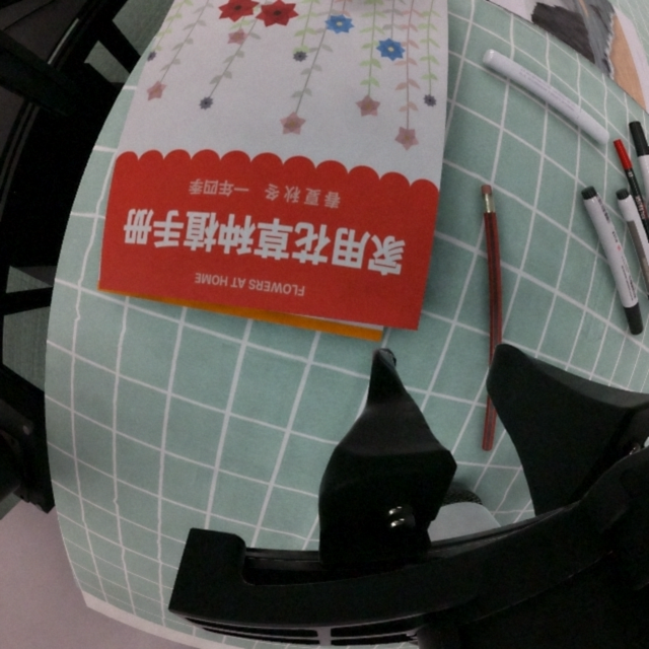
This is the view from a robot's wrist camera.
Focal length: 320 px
How far apart are pixel (545,53) and the dark red pencil at (493,325) in real space, point to point? In cm, please. No need to be exact. Just the number. Answer: 25
How far apart are the white marker at (617,257) and pixel (364,377) in real space, point to point? In cm, please. No need to be exact. Just the number. Answer: 23
How far apart are pixel (519,226) and pixel (71,217) in real space, point to point? In cm, please. No need to be exact. Just the number. Answer: 30
How far apart are pixel (320,501) and pixel (428,346) in real space, point to point? In cm, please. No need to be exact. Just the number. Answer: 15
By what amount is pixel (364,377) deeper than pixel (320,501)? In cm, please. No need to be exact. Just the number. Answer: 14
The white marker at (617,257): more than 9.2 cm from the lens or not? Answer yes or no. Answer: yes
Can you tell if the dark red pencil at (493,325) is more than 7 cm away from the camera? Answer yes or no. Answer: yes
Tell me the distance from the viewpoint to pixel (327,394). In cm, please. No need to be exact. Just the number. Answer: 19
